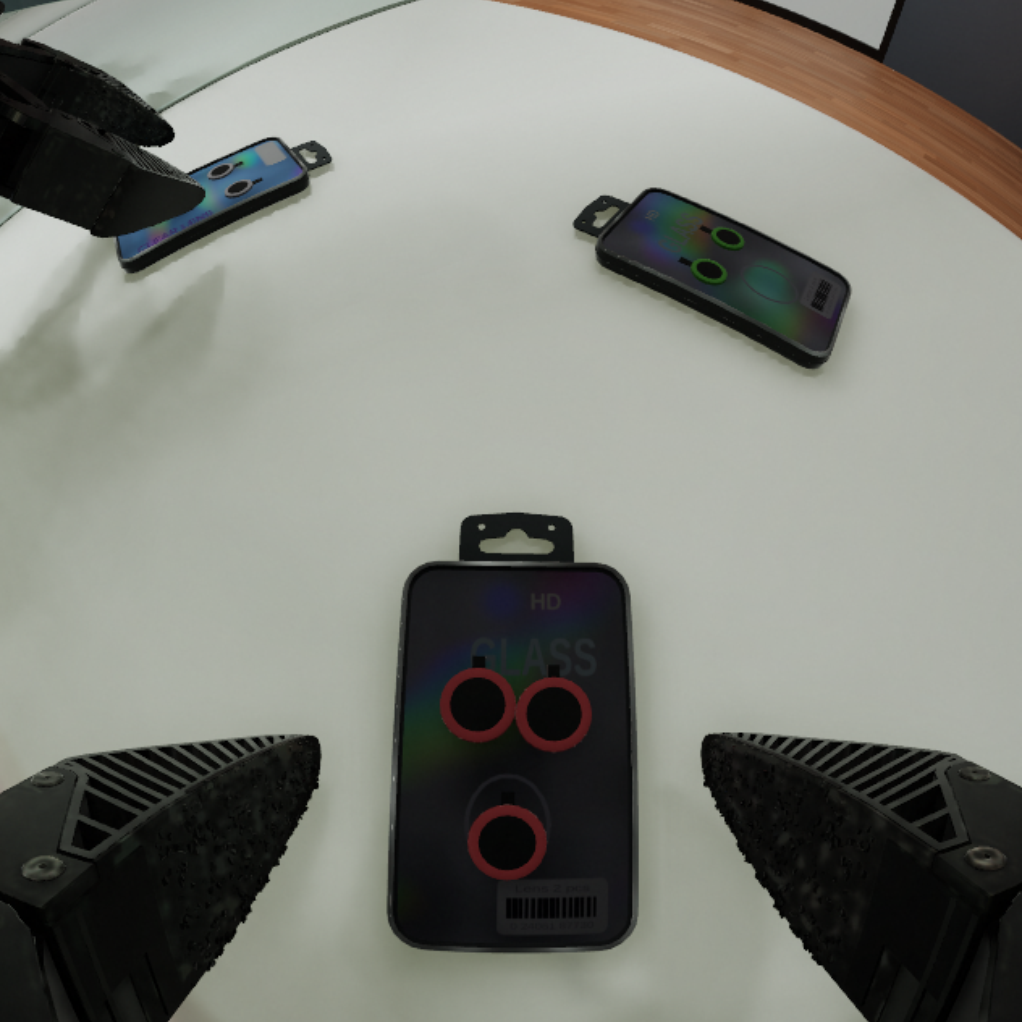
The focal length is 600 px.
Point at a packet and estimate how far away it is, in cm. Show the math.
Pixel: (498, 657)
Edges: (393, 733), (636, 733)
Size in pixels = 636 - 393 = 243 px
True size ~ 5.5 cm
Distance = focal length * true size / size in pixels = 600 * 5.5 / 243 = 13.6 cm
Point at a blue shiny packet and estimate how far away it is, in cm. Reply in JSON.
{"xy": [240, 178], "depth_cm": 22.3}
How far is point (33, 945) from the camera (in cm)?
3.1
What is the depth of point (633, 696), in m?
0.130
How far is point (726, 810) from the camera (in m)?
0.098
